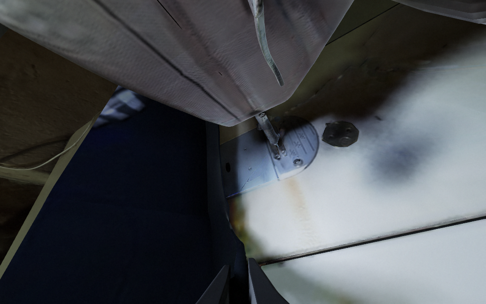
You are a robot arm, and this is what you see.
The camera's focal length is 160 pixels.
For the TCP to aim directly at the dark octagonal disc at (331, 136), the required in-plane correction is 2.9 inches right and 2.9 inches up.
The image puts the dark octagonal disc at (331, 136) at a depth of 5.0 inches.
